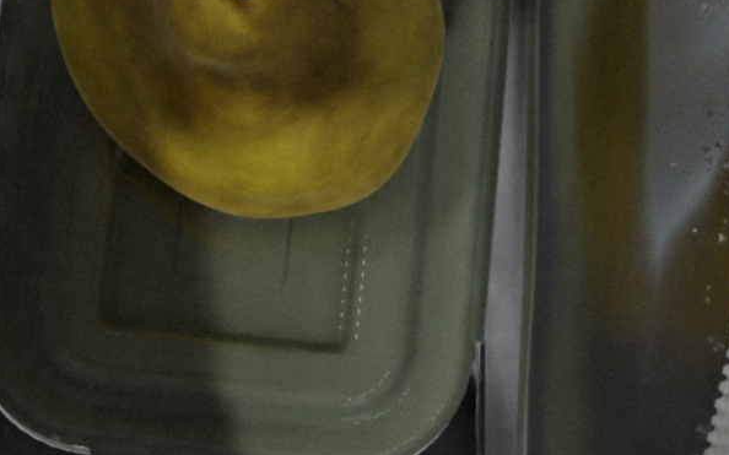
Give me the depth of the yellow pear seen at column 198, row 9. Measure in meters. Answer: around 0.198 m
Report the depth value at the spot at pixel column 439, row 175. Measure in meters. Answer: around 0.291 m
Which would the camera see as farther away: the spot at pixel column 702, row 43 or the spot at pixel column 412, row 151? Answer: the spot at pixel column 412, row 151
